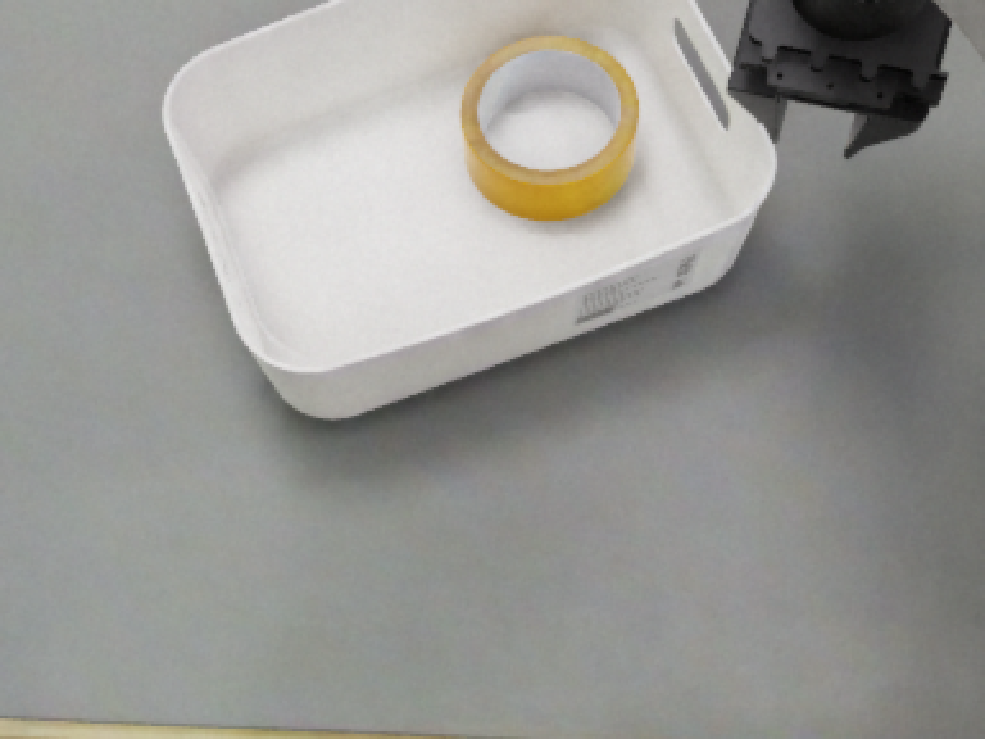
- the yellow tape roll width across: 92 millimeters
